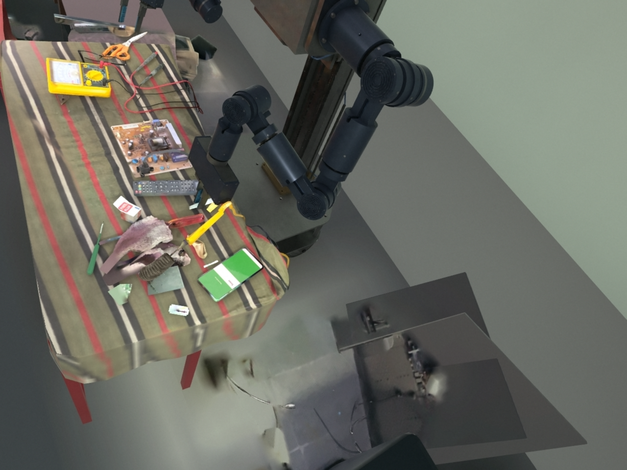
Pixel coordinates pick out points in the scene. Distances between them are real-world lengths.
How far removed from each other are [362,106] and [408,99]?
0.099 meters

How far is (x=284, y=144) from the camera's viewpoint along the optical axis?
98.0 cm

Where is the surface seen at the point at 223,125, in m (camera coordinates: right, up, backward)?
(-0.199, 0.242, -0.966)

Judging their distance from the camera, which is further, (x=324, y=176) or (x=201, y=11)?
(x=201, y=11)

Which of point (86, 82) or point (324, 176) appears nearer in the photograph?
point (324, 176)

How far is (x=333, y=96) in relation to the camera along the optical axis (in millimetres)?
1443

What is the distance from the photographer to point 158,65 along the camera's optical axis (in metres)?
1.419

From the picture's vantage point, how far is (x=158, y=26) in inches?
86.58

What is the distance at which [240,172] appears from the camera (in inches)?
69.46

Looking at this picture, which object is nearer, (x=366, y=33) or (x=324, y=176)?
(x=366, y=33)

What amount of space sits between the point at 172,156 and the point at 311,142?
1.819ft

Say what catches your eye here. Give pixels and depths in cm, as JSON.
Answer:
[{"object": "pinkish purple rag", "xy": [113, 268], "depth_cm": 98.7}, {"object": "smartphone", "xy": [221, 287], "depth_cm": 103.9}, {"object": "ribbed curved cylinder", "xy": [162, 276], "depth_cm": 101.4}, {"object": "yellow soldering iron", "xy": [214, 218], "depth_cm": 101.3}, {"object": "yellow multimeter", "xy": [73, 82], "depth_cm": 121.3}, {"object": "grey remote control", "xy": [151, 189], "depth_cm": 113.2}]

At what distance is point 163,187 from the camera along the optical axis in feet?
3.759

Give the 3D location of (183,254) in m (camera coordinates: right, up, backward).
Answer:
(-0.312, -0.048, -1.049)

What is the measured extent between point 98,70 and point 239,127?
610mm

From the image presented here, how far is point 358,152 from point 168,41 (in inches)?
63.77

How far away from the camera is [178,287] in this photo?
101.1cm

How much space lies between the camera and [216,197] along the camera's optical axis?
1043 millimetres
